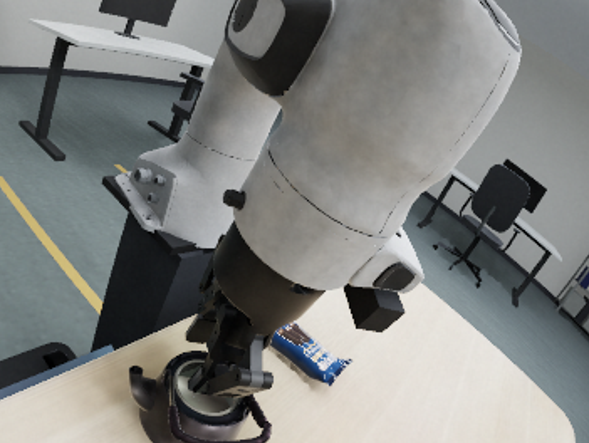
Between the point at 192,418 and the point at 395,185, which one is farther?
the point at 192,418

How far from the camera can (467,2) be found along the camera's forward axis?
14.1 centimetres

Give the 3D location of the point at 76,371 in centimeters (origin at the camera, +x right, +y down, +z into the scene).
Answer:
(-19.3, 13.3, 31.2)

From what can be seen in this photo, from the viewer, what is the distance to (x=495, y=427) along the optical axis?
1.866ft

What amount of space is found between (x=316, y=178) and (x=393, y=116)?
4.7cm

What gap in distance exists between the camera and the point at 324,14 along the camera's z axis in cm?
18.3

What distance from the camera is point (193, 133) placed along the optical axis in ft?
1.76

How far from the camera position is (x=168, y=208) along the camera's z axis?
0.55 meters

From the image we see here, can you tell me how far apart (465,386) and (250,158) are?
51.0 centimetres

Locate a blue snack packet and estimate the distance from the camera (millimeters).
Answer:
(311, 364), 450 millimeters

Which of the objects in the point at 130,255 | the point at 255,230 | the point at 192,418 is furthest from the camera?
the point at 130,255

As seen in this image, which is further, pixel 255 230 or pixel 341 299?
pixel 341 299

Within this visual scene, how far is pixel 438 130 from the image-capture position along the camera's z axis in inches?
6.55

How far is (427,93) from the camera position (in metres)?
0.16

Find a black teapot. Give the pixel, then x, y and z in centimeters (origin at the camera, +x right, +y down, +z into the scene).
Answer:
[197,420], at (-7.0, 15.1, 28.0)

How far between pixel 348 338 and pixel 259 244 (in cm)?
40.5

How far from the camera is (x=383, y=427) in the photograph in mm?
449

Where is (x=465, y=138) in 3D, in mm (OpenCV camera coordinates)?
(78, -39, 175)
